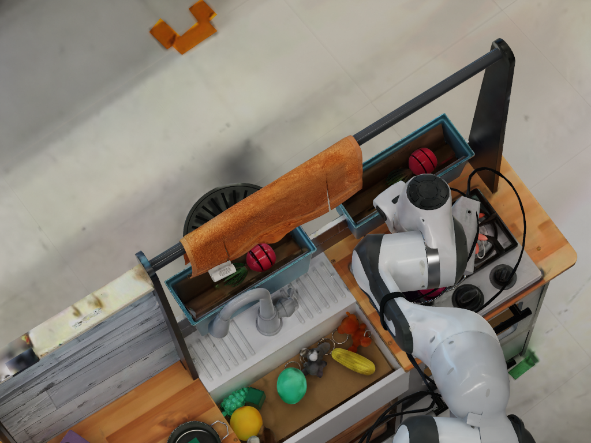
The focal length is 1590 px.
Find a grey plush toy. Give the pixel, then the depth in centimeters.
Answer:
[314,360], 298.8 centimeters

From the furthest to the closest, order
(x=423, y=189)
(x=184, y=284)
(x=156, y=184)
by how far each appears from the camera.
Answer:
(x=156, y=184), (x=184, y=284), (x=423, y=189)

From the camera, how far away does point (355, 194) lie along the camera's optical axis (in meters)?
2.934

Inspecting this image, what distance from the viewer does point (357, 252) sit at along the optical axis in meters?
2.538

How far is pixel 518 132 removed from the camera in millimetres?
3714

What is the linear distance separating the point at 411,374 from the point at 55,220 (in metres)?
1.026

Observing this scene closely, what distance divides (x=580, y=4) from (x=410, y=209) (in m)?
1.482

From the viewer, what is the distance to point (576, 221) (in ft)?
11.907

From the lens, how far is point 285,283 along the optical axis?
9.594 ft

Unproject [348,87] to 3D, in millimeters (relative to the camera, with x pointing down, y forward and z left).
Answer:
(-317, 3771, -127)

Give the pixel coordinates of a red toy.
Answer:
(418, 157)

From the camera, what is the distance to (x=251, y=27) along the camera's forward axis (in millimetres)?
3838

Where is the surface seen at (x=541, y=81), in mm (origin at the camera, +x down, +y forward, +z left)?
(-333, 3760, -583)

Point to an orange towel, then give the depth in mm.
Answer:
(251,222), 2542 mm

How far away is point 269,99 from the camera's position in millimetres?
3768

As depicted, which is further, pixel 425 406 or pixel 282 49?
pixel 282 49

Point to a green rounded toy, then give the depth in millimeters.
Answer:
(291, 383), 2955 millimeters

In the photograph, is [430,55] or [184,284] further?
[430,55]

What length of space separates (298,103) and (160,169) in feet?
1.191

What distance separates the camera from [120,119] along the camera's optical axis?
3.763m

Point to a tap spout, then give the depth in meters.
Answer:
(215,329), 2.803 meters

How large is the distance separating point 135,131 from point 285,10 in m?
0.474
